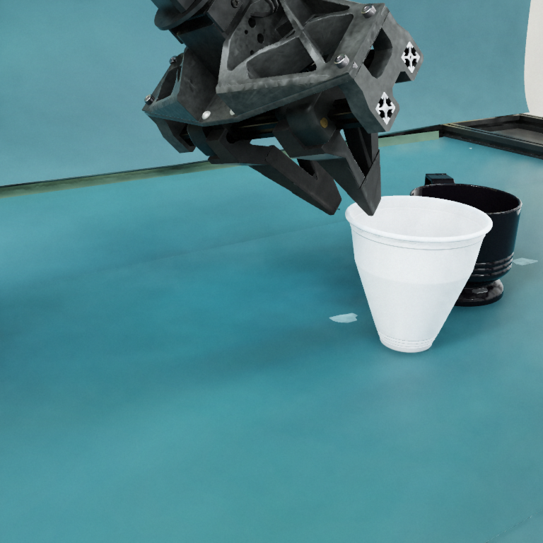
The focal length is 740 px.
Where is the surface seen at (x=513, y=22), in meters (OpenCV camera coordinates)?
(0.349, -0.359, 1.067)

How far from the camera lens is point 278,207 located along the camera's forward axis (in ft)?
2.297

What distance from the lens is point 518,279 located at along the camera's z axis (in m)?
0.539

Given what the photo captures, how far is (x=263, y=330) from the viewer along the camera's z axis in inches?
17.83

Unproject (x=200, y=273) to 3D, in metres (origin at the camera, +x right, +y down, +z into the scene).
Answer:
(-0.052, 0.002, 0.537)

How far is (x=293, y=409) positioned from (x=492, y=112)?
32.31 inches

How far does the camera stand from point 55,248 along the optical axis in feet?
1.914

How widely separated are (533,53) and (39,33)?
93.3 cm

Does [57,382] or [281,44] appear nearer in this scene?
[281,44]

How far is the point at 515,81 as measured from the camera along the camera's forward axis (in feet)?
3.601

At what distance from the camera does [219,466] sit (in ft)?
1.068

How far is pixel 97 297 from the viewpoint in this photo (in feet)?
1.623

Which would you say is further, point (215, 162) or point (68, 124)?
point (68, 124)

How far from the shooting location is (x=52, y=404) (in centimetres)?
37.1

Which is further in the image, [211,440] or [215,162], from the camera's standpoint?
[215,162]

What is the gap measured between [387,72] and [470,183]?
19.91 inches

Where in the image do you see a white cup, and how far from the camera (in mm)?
[425, 240], 377 mm

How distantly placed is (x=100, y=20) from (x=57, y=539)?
1.903ft
